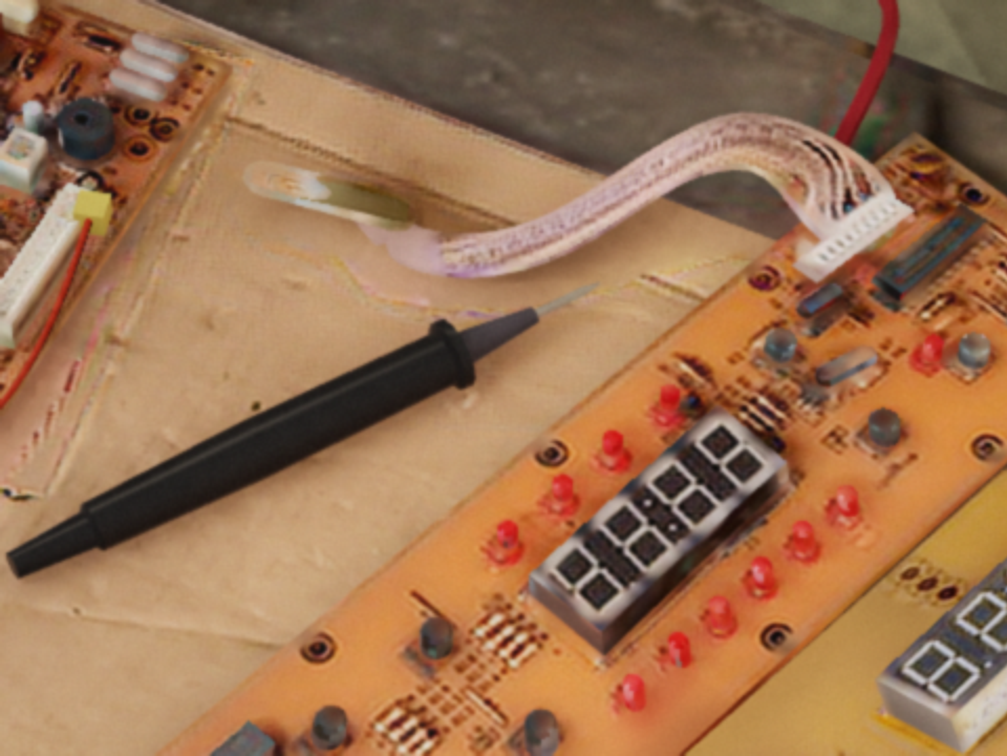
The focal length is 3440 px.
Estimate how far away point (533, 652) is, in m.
0.611
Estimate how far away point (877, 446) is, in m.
0.645
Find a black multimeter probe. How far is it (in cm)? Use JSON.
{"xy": [456, 358], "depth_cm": 64.3}
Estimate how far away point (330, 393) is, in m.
0.635
